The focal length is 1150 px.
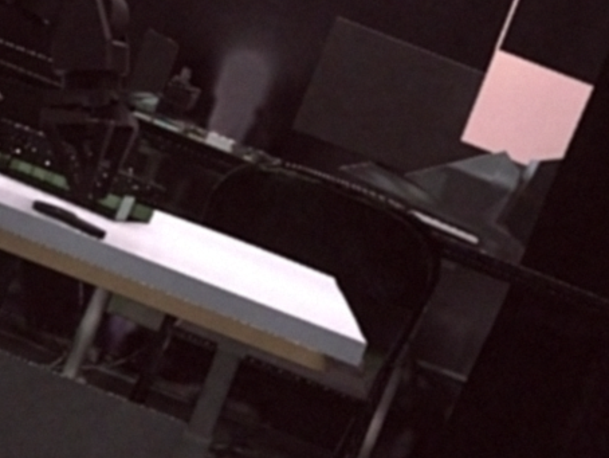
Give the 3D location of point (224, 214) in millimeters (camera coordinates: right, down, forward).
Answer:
(-147, -27, 2121)

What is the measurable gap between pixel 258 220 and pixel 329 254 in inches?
5.66

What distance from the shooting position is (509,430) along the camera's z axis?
8.025 feet

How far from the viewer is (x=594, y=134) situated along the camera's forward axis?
243.3cm

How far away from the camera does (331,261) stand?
2.122m

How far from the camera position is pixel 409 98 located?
3.033 m

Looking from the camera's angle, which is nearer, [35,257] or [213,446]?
[35,257]

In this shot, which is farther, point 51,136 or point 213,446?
point 213,446

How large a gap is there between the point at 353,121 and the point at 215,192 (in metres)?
1.009

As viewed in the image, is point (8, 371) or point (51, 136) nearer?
point (51, 136)

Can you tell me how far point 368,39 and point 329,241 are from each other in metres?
1.065

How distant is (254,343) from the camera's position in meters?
1.105

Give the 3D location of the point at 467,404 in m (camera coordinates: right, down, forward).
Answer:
(0.347, 0.374, 2.474)

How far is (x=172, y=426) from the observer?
1.559m

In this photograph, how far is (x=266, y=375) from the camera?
2098 millimetres

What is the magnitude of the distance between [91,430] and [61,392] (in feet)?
0.216

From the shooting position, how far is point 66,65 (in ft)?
3.560
